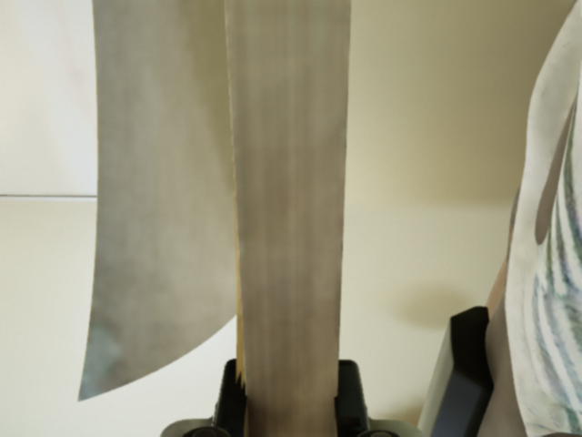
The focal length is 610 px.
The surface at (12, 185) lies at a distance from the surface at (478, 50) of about 1.3 m.
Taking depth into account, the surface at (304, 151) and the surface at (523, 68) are 1.5 m apart.
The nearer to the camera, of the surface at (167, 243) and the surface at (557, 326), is the surface at (167, 243).
